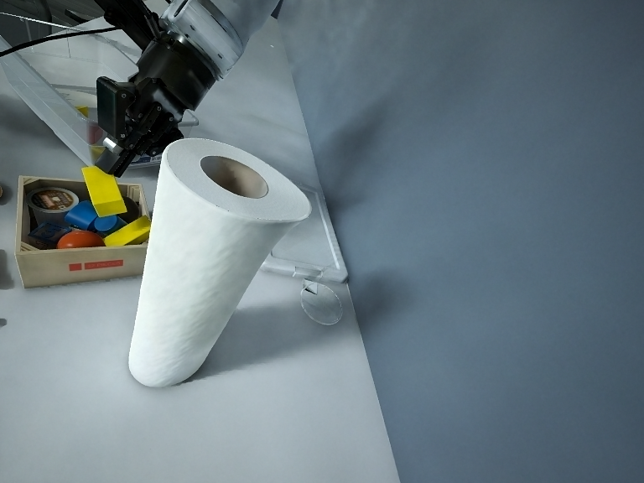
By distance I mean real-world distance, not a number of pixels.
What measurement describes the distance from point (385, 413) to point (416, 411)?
65 mm

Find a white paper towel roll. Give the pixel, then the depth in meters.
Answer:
(208, 267), 0.191 meters

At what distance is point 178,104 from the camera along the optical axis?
0.36m

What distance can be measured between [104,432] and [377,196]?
53.2 cm

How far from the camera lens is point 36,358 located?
0.29 meters

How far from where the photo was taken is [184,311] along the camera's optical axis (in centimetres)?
22.4

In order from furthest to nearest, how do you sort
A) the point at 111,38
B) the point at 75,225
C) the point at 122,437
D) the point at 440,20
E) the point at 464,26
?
1. the point at 111,38
2. the point at 440,20
3. the point at 464,26
4. the point at 75,225
5. the point at 122,437

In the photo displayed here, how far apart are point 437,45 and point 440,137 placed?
208 millimetres

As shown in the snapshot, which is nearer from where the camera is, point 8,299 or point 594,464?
point 594,464

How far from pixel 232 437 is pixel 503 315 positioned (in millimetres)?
338

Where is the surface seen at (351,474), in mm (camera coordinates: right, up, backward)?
(38, -296, -355)

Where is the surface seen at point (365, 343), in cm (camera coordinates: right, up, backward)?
(7.8, -18.5, -50.6)

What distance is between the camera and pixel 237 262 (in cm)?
19.6

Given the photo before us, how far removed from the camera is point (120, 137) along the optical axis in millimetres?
319

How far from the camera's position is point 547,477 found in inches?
9.72

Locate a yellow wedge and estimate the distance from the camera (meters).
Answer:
[98,180], 0.334 meters

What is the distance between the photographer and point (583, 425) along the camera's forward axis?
0.770 feet

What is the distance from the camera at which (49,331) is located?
1.013 feet

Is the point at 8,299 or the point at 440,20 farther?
the point at 440,20
